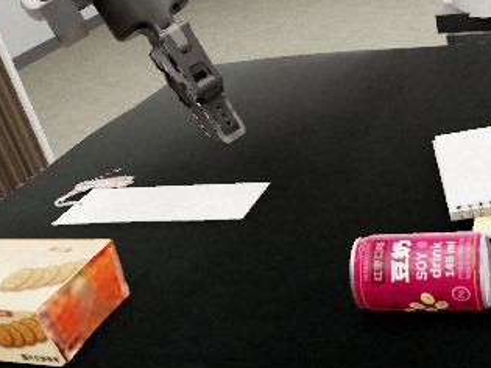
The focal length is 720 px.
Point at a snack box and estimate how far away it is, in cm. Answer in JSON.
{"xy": [16, 306], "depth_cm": 50.9}
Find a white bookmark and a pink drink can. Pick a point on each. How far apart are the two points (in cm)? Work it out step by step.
White bookmark: at (109, 208), depth ~ 73.7 cm
Pink drink can: at (449, 268), depth ~ 45.7 cm
Offset across the image ~ 30.3 cm
Depth offset = 73.7 - 45.7 = 28.0 cm
Distance = sqrt(offset across the image**2 + depth offset**2) = sqrt(30.3**2 + 28.0**2) = 41.3 cm
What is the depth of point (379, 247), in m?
0.479
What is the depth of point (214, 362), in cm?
49.3
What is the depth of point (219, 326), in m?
0.527
